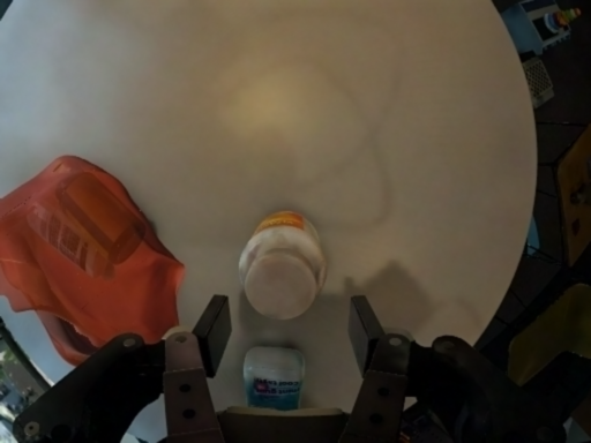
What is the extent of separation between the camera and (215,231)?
232mm

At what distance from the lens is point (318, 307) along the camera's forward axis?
0.810ft

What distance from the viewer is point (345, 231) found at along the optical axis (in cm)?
23.2

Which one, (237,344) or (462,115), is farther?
(237,344)

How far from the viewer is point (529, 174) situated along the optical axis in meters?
0.220

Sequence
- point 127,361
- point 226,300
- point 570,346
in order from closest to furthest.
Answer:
1. point 127,361
2. point 226,300
3. point 570,346

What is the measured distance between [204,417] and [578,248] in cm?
121.4

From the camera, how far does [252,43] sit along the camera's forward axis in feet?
0.654

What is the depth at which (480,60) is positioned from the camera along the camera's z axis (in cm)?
19.7

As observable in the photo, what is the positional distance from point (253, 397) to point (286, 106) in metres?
0.272

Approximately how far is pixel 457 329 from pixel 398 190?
18.1cm

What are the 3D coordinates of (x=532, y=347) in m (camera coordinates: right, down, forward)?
(0.930, 0.495, 0.689)

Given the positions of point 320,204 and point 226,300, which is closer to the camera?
point 226,300

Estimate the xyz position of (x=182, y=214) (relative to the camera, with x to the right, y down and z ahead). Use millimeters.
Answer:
(-101, -7, 229)

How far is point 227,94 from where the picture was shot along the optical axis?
209 millimetres

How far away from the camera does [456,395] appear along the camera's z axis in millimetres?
63

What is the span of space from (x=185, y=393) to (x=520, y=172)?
0.331m
